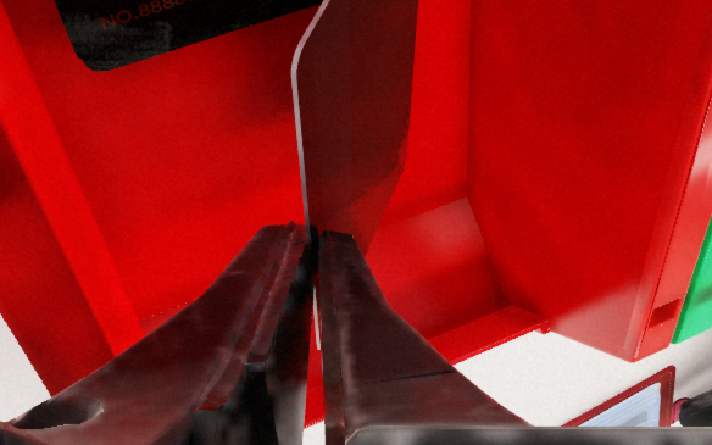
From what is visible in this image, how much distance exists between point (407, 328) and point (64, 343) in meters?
0.048

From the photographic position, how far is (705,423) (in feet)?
1.338

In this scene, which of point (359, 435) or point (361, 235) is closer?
point (359, 435)

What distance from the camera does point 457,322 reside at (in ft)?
0.815

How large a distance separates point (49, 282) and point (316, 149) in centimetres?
4.3

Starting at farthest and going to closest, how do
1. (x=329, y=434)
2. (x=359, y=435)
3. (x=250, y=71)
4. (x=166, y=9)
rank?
(x=250, y=71), (x=166, y=9), (x=329, y=434), (x=359, y=435)

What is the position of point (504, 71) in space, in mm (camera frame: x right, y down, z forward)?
(35, -35, 203)

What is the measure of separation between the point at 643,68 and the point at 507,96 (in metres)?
0.055

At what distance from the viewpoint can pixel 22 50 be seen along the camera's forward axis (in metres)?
0.168

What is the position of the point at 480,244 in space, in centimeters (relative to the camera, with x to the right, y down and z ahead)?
(3.6, 0.6, 25.3)

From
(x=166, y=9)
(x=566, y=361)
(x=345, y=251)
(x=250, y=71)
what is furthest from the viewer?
(x=566, y=361)

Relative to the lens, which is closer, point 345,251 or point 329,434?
point 329,434

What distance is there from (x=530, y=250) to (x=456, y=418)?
155 mm

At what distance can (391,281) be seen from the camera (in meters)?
0.247

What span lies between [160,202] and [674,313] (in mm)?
120

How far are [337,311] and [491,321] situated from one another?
0.142 m

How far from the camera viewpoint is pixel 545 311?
230 millimetres

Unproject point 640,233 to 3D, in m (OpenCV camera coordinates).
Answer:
(0.057, 0.002, 0.173)

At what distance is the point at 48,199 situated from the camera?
0.111m

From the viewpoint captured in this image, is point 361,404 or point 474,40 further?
point 474,40

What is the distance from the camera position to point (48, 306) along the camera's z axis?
111 millimetres

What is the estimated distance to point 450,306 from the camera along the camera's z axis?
25.0cm

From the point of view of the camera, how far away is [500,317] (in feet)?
0.800
